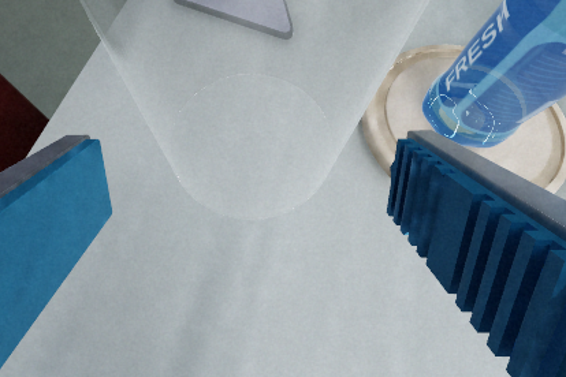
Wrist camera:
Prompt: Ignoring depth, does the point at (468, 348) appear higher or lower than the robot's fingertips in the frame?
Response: Lower.

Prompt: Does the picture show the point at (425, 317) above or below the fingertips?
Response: Below.

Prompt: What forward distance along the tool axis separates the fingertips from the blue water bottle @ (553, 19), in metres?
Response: 0.105 m.

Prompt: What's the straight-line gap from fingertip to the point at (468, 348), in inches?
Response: 9.6 in.

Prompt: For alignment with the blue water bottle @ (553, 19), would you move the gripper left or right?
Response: Right.

